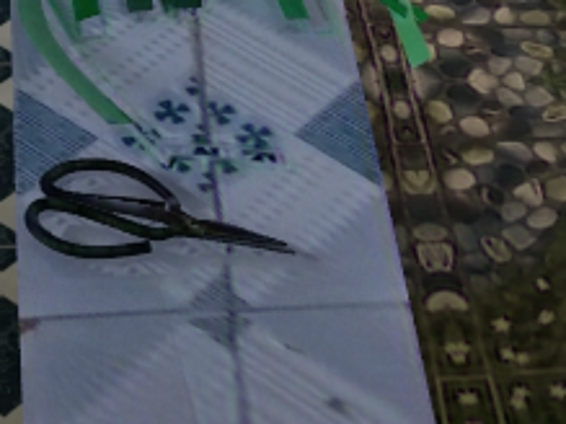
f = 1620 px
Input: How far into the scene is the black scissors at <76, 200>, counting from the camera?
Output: 1.030 m
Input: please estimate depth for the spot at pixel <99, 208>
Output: 1.030 m
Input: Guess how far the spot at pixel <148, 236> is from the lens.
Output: 1.016 m
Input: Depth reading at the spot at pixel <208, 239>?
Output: 1.021 m
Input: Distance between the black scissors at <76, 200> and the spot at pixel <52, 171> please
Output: 0.028 m
